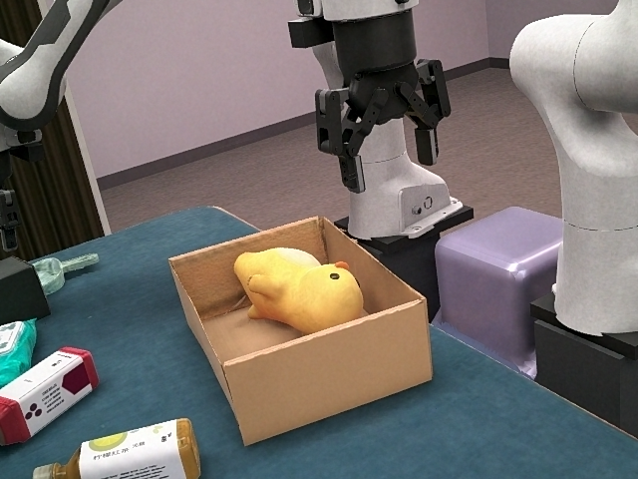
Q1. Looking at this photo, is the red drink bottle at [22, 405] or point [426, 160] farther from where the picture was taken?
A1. the red drink bottle at [22, 405]

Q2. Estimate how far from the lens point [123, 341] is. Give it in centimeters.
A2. approximately 120.6 centimetres

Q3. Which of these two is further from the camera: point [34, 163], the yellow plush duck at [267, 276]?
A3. point [34, 163]

